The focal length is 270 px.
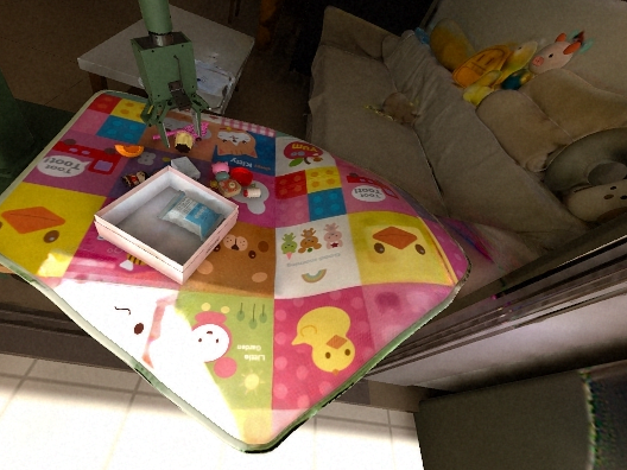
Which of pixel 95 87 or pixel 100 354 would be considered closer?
pixel 100 354

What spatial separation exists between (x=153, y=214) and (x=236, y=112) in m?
1.54

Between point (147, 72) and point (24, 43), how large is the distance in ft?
6.61

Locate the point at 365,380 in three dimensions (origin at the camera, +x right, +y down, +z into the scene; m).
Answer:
(0.190, 0.556, 1.080)

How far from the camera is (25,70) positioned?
132.7 centimetres

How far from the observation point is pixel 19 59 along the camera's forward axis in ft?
4.45

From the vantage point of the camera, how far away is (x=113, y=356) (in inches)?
31.55

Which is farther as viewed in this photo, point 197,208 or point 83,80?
point 83,80

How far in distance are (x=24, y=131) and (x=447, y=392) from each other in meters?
1.76

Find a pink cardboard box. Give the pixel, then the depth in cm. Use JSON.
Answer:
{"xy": [133, 230], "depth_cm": 54.4}

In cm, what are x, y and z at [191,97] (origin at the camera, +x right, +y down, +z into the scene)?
(-26.2, -29.4, 53.5)

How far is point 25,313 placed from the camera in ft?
2.50

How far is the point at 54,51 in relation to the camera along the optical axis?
1.50 m

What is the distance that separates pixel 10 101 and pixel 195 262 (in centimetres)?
71.5

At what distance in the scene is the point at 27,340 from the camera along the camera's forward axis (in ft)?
2.43

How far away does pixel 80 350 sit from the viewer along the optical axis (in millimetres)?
776

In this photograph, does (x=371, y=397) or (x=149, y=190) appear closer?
(x=149, y=190)

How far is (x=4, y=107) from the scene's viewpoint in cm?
62.2
